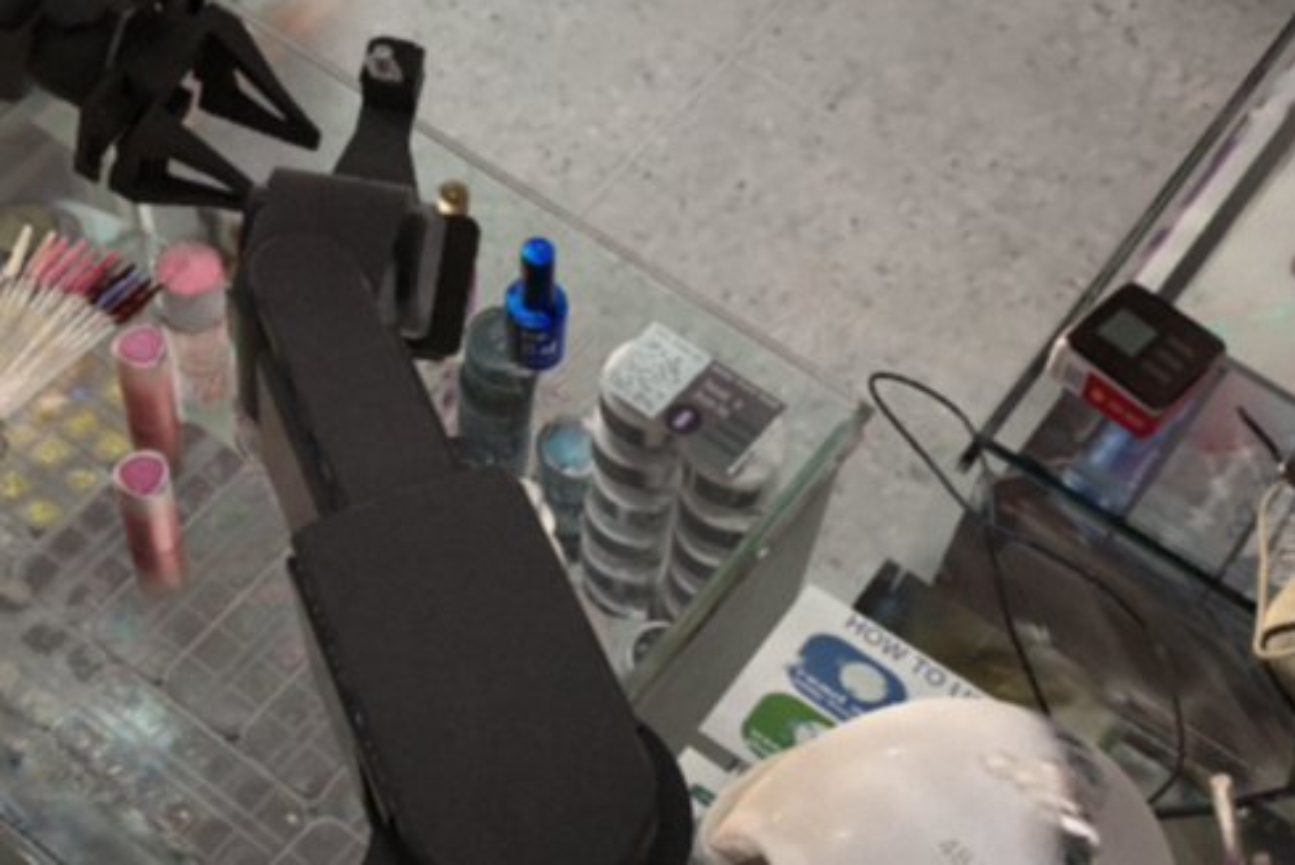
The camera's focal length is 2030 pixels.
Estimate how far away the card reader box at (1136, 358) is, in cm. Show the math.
Physical size ~ 7.4 cm
Edges: (1078, 317), (1191, 397)
Size in pixels = sqrt((1191 - 1078)**2 + (397 - 317)**2) = 138 px
Depth = focal length * physical size / size in pixels = 2030 * 7.4 / 138 = 108.9 cm
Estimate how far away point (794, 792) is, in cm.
89.9
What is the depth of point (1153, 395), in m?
1.075
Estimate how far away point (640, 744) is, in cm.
63.8
